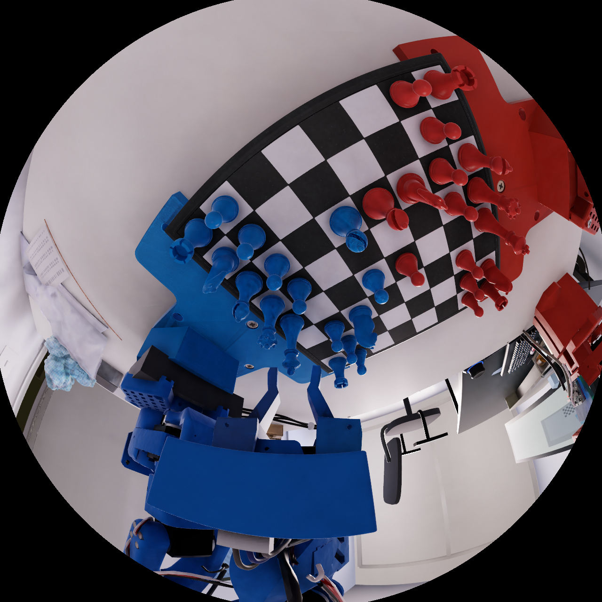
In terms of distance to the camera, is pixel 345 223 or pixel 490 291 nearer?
pixel 345 223

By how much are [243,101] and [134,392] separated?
21.0 cm

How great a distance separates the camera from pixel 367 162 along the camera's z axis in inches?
3.26

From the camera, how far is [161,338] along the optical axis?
15.7 cm

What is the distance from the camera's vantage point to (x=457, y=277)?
12.6cm

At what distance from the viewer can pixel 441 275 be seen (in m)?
0.126

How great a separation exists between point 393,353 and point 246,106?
24.7 cm

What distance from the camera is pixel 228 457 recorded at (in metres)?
0.031

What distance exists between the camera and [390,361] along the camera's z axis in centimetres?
22.3

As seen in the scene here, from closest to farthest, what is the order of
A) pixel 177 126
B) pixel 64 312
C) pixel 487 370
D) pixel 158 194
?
1. pixel 177 126
2. pixel 158 194
3. pixel 64 312
4. pixel 487 370

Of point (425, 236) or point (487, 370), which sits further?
point (487, 370)

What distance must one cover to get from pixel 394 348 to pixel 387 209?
0.166 m

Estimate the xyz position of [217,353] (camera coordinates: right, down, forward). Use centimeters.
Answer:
(-7.6, 4.8, 18.0)

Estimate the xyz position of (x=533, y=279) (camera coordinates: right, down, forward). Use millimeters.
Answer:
(280, -26, 143)

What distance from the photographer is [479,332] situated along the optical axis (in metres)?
0.198

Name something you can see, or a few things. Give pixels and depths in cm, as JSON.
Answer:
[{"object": "blue pawn", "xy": [372, 277], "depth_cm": 12.0}, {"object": "white bag", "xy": [80, 343], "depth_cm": 16.0}, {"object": "blue rook", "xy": [186, 245], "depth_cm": 8.4}, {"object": "red bishop", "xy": [472, 158], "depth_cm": 6.5}, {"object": "red knight", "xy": [504, 282], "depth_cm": 9.9}]

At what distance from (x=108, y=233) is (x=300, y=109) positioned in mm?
163

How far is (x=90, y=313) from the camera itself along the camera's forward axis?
167 millimetres
